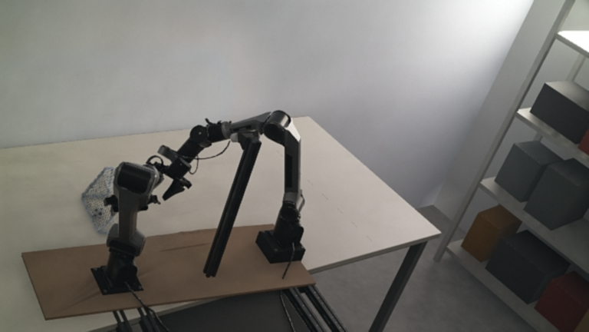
Is pixel (x=23, y=318) nearer to the point the photo was taken from than the goal seen at (x=90, y=196)? Reply YES or NO.
=> YES
pixel (x=373, y=306) vs pixel (x=304, y=234), which is further away
=> pixel (x=373, y=306)
Can you estimate how far pixel (x=373, y=306) is from the goal seen at (x=90, y=196) (m)?
=> 1.72
How far does pixel (x=114, y=323) lie from the point of view of this shot (m)?
=> 2.21
Guess how far pixel (x=38, y=233) is from the lens. Give it in m.
=> 2.41
How far into the scene is pixel (x=286, y=127), counting from the camera (m)?
=> 2.46
Could you estimate how far pixel (x=348, y=283) is from the camera (m)?
=> 3.97
